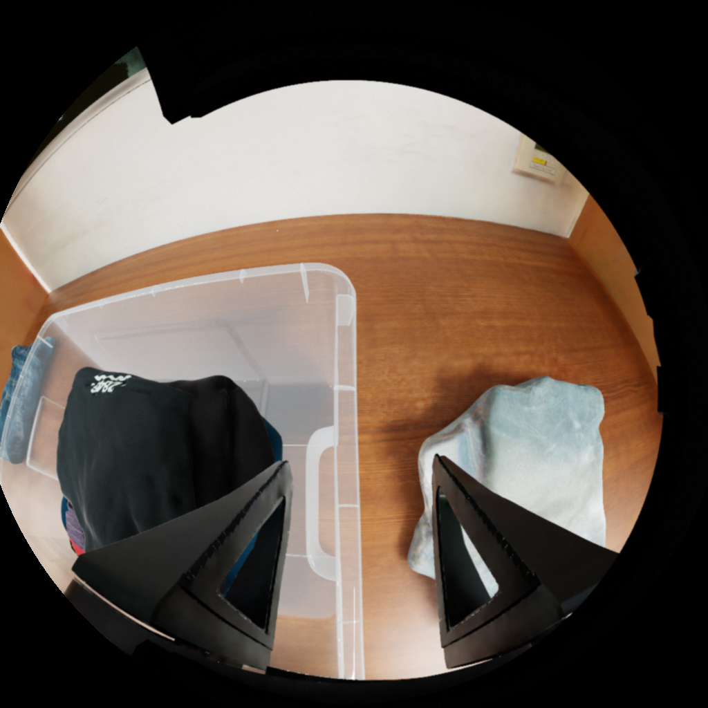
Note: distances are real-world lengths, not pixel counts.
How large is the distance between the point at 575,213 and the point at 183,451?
0.807 metres

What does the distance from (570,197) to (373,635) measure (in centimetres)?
80.2

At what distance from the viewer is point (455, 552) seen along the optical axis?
0.206 ft

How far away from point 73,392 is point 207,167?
0.415m

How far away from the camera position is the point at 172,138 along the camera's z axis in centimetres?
25.8

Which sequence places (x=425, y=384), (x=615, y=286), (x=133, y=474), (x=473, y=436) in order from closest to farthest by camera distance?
(x=133, y=474)
(x=473, y=436)
(x=425, y=384)
(x=615, y=286)

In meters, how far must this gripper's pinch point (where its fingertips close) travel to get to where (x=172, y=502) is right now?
0.133

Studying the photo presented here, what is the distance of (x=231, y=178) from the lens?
35.8 cm

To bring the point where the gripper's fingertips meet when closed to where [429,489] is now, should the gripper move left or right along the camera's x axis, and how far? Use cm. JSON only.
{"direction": "right", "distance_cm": 5.3}

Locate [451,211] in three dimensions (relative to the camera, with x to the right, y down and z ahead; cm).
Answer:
(19.6, -28.7, 44.6)

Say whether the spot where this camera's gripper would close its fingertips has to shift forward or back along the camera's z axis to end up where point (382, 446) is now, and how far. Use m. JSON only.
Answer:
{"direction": "forward", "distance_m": 0.138}

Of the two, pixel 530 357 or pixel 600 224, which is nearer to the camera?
pixel 530 357

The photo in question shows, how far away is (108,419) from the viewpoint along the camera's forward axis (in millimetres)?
136

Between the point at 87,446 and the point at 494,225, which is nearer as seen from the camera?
the point at 87,446

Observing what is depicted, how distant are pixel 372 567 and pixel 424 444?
4.73 inches

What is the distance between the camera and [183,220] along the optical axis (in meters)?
0.410

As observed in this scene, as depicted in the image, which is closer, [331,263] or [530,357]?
[530,357]

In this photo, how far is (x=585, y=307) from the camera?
32.9 cm

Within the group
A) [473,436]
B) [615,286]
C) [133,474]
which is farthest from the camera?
[615,286]

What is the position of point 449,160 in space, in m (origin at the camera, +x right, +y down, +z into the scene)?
(0.170, -0.345, 0.350)

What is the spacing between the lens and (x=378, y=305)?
12.63 inches

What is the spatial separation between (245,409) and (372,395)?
0.125 meters

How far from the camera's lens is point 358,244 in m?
0.393

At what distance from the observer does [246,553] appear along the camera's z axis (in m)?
0.149

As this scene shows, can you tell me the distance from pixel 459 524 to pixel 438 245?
16.38 inches

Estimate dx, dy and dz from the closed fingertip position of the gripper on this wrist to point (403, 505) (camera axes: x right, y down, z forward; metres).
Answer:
(0.042, 0.088, 0.108)

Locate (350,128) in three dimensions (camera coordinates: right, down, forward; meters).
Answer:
(-0.005, -0.361, 0.308)
